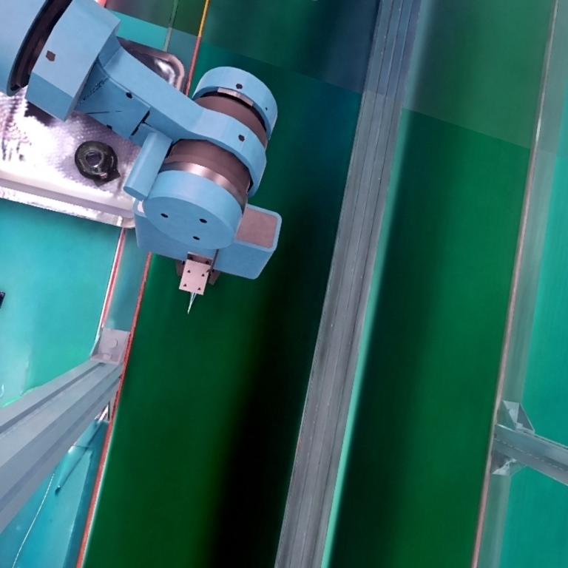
Which of point (537, 285) and point (40, 136) is at the front, depth-wise?
Point (40, 136).
Along the optical axis, what's the offset from point (126, 73) to point (330, 312)?
0.379 m.
Tell me the distance from the viewpoint to point (214, 200).
0.219 m.
Could you estimate how far point (269, 10) is from the camera?
0.604 m.
